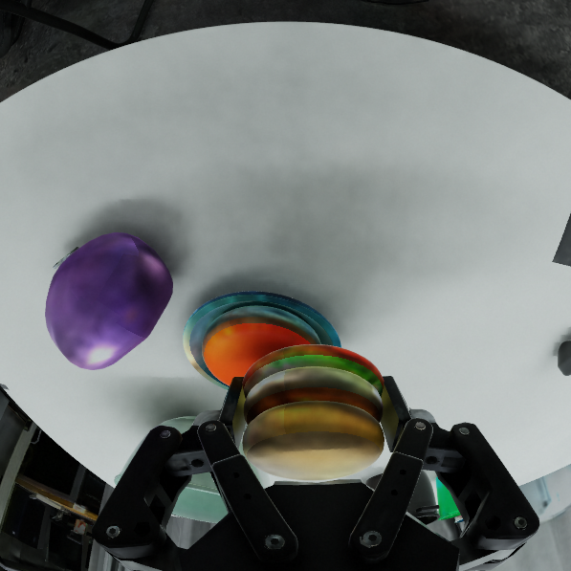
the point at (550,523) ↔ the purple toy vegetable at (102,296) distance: 140 cm
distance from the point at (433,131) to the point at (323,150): 5 cm
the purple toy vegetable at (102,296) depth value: 11 cm
